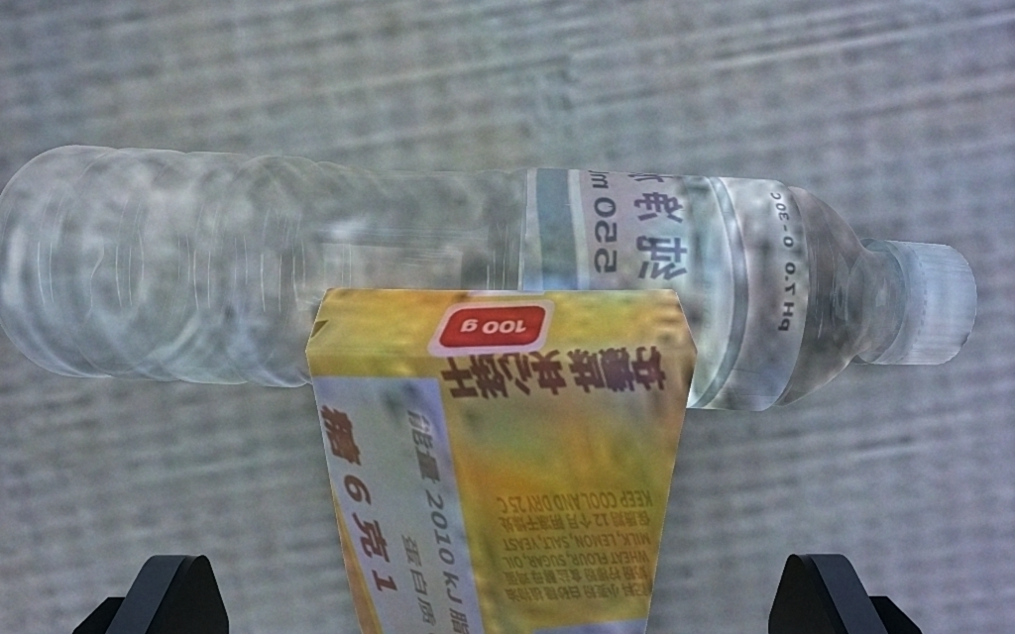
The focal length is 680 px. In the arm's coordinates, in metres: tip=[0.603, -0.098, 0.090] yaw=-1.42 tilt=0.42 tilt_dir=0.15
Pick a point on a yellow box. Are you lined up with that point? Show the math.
Yellow box: pixel (447, 437)
Going straight down, the gripper lands at: (500, 488)
Gap right in the picture ≈ -0.010 m
Gap up in the picture ≈ 0.013 m
Picture right, in the arm's axes = (cos(yaw), sin(yaw)) = (cos(-1.42), sin(-1.42)) = (0.150, -0.989)
Picture up, in the arm's axes = (-sin(yaw), cos(yaw)) = (0.989, 0.150)
Move = gap right × picture right + gap up × picture up = -0.010 × (0.150, -0.989) + 0.013 × (0.989, 0.150) = (0.011, 0.012) m
Goal = tip + move = (0.603, -0.098) + (0.011, 0.012) = (0.614, -0.086) m
Length of the move = √(0.011² + 0.012²) = 0.016 m
Lined up (within 0.02 m)? 0.016 < 0.02, so yes
